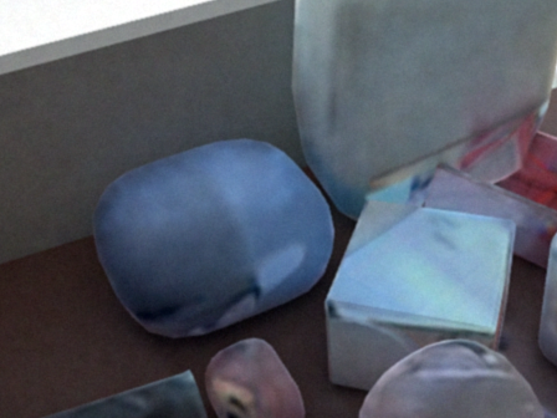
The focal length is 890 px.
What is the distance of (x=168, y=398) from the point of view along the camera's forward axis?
51.8cm

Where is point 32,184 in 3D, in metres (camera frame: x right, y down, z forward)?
(-0.195, -0.019, 0.722)

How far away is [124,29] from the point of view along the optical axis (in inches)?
27.78

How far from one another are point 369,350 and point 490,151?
0.759 ft

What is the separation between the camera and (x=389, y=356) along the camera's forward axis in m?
0.570

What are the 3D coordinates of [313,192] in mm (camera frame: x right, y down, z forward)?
(26, -12, 657)

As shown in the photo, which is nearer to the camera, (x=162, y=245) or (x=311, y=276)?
(x=162, y=245)

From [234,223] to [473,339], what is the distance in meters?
0.184

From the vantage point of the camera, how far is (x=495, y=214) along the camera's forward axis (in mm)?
688

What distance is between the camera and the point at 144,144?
2.452ft

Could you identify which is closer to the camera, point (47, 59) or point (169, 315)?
point (169, 315)

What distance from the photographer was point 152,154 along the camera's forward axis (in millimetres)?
756

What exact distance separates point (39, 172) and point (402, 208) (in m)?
0.293

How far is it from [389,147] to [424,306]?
0.162 m

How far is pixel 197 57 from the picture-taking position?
2.377 feet

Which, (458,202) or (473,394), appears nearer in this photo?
(473,394)

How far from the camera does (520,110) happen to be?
0.699 meters
